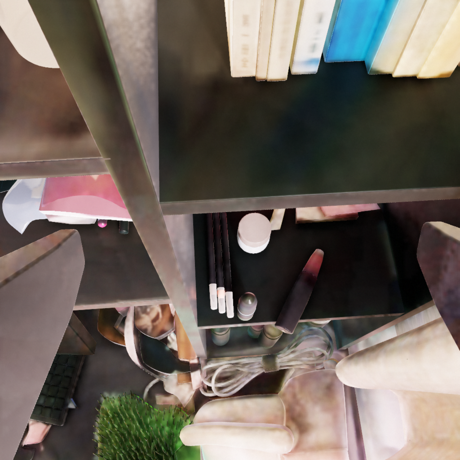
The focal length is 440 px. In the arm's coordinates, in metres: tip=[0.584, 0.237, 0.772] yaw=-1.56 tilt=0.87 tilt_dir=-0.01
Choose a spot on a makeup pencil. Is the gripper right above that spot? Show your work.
Makeup pencil: pixel (211, 264)
Where the gripper would land: (226, 386)
Gap right in the picture ≈ -0.018 m
Gap up in the picture ≈ 0.127 m
Picture right, in the arm's axes = (cos(yaw), sin(yaw)) = (cos(-1.56), sin(-1.56)) = (0.011, -1.000)
Picture up, in the arm's axes = (-sin(yaw), cos(yaw)) = (1.000, 0.011)
Move = gap right * picture right + gap up * picture up = -0.018 * (0.011, -1.000) + 0.127 * (1.000, 0.011) = (0.127, 0.019) m
New position = tip + move = (0.584, 0.237) + (0.127, 0.019) = (0.711, 0.256) m
Length of the move = sqrt(0.127^2 + 0.019^2) = 0.128 m
Lined up (within 0.02 m)? 0.128 >= 0.02, so no
